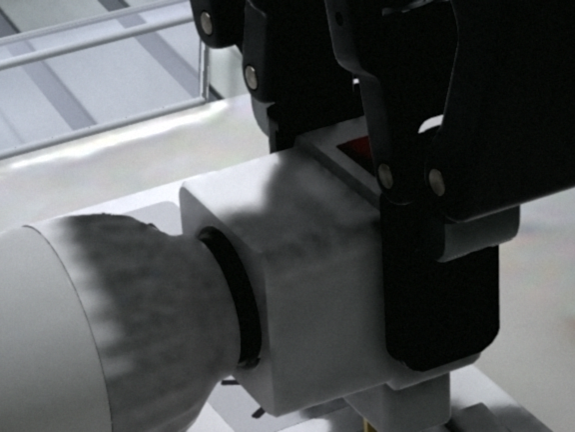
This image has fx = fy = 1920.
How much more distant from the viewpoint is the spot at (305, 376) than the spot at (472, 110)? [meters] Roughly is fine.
That's about 0.05 metres.
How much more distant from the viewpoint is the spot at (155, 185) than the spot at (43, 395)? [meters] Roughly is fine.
That's about 0.27 metres.
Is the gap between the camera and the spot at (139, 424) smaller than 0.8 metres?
yes
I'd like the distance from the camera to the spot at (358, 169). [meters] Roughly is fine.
0.38 metres from the camera.
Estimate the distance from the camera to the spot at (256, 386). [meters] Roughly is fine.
About 0.37 metres.
